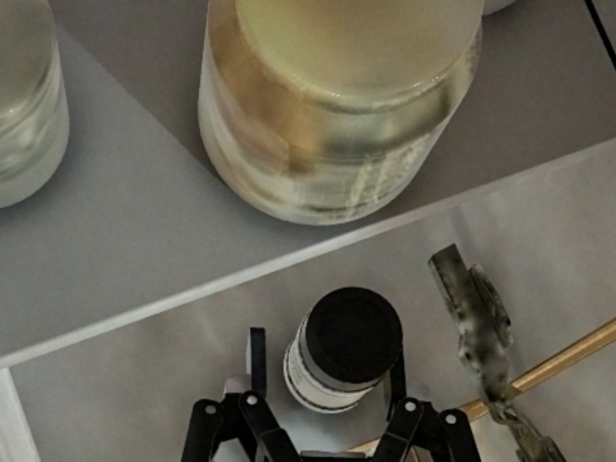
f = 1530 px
In camera coordinates, the surface at (139,389) has a depth of 75.7 cm.
In camera coordinates, the surface at (597,308) has a depth of 58.2 cm.
In camera coordinates, the surface at (480,309) has a depth of 71.1 cm.
In camera coordinates, the surface at (573,325) has a depth of 61.5 cm.
In camera coordinates, the surface at (454,398) has a depth of 77.2 cm.
In camera coordinates, the surface at (182,94) has a depth of 46.8 cm.
Measured from the camera, the surface at (533,352) is 67.9 cm away.
The surface at (597,308) and the surface at (139,389) are 26.6 cm apart.
